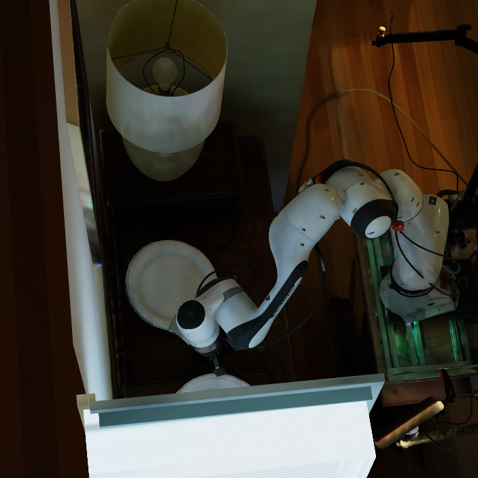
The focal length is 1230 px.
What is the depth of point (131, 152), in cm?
321.5
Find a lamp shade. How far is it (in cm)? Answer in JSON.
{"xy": [190, 35], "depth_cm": 307.7}
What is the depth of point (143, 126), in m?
2.981
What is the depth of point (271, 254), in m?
3.472
